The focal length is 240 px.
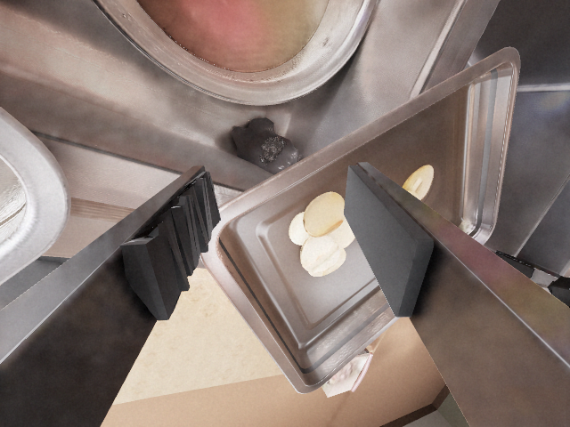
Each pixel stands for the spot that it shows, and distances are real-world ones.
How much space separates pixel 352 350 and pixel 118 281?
0.302 meters

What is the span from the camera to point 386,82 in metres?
0.282

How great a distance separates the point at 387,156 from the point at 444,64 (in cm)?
10.7

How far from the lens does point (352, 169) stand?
0.257 feet

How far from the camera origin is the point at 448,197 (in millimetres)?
323

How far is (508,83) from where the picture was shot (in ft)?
0.804

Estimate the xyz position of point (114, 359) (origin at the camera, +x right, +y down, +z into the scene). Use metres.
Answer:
(-0.027, 0.023, 0.038)

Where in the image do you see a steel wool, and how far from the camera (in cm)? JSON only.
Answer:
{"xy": [273, 148], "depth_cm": 38.2}

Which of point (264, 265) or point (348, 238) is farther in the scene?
point (348, 238)

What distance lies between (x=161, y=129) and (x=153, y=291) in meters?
0.379

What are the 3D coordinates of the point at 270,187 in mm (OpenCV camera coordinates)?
(-10, -17, 156)

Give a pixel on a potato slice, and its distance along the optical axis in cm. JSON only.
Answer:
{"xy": [423, 177], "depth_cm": 27.7}

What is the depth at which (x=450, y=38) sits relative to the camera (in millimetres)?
232

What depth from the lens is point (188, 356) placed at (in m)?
1.372

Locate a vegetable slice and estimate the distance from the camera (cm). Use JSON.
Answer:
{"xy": [321, 252], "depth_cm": 23.4}

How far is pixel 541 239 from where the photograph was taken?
911 millimetres

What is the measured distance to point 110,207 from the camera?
0.159 m

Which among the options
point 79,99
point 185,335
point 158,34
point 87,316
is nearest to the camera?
point 87,316

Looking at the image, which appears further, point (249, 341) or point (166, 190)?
point (249, 341)

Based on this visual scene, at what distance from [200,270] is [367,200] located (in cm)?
124.4
